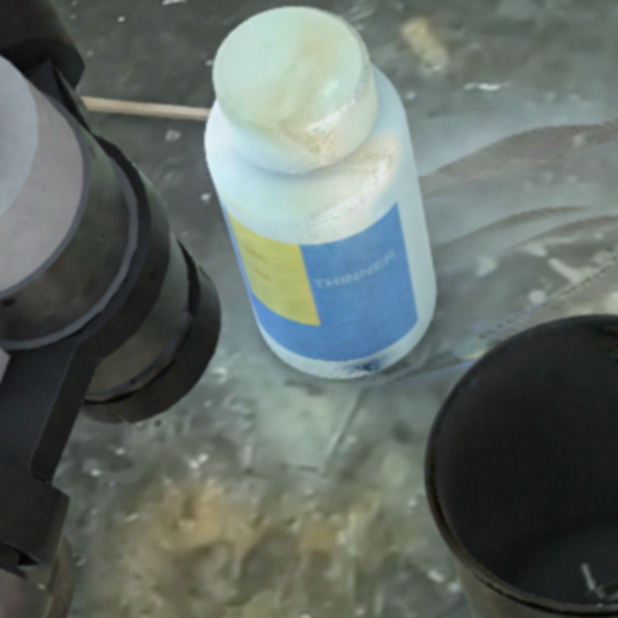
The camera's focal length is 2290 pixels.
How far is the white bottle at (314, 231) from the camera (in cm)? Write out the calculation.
Actual size ≈ 6.8 cm
Edge pixels: (236, 250), (423, 206)
Size in the image = √((423 − 236)² + (250 − 206)²) = 192 px
Depth = focal length × actual size / size in the image = 2290 × 6.8 / 192 = 81.1 cm
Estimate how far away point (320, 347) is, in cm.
84.4
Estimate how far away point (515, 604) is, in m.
0.676
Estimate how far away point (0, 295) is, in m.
0.591
